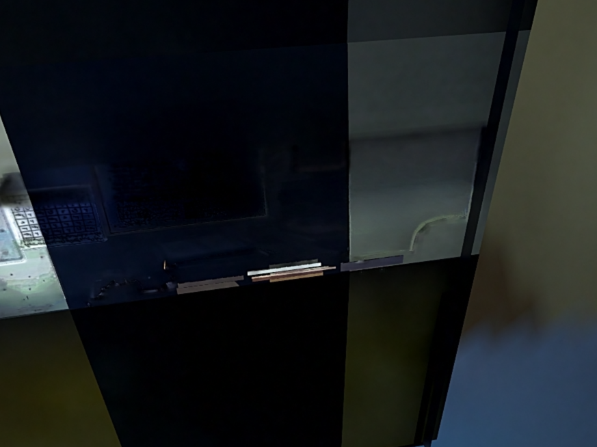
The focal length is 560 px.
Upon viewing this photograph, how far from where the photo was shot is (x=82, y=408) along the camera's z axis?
132.6 cm

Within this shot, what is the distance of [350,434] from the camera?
62.61 inches

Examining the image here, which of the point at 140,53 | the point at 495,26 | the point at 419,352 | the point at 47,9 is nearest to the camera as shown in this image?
the point at 47,9

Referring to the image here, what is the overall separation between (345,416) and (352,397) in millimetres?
84

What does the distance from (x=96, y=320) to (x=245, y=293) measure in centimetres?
30.5

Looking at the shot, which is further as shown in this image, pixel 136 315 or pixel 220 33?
pixel 136 315

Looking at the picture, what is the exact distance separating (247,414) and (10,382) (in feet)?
1.816

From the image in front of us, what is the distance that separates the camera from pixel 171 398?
1.358 metres

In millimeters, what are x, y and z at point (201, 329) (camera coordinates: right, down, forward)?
(-210, 230, 1233)

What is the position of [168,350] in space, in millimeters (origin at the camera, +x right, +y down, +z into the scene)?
(-286, 281, 1256)

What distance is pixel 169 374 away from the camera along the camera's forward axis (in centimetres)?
130.6

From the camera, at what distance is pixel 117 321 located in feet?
3.860

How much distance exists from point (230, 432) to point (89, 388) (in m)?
0.393

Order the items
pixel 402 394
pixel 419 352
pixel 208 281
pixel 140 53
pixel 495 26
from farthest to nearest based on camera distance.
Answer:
pixel 402 394, pixel 419 352, pixel 208 281, pixel 495 26, pixel 140 53

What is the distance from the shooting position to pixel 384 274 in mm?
1223

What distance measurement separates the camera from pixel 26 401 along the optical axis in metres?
1.279

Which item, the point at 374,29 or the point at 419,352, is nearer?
the point at 374,29

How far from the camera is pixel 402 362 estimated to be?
1428mm

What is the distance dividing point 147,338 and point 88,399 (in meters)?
0.237

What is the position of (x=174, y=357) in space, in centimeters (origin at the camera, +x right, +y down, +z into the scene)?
(-27.7, 29.8, 127.1)

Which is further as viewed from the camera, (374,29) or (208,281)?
(208,281)

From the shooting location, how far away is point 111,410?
4.422 feet

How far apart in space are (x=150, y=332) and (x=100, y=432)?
0.367 metres
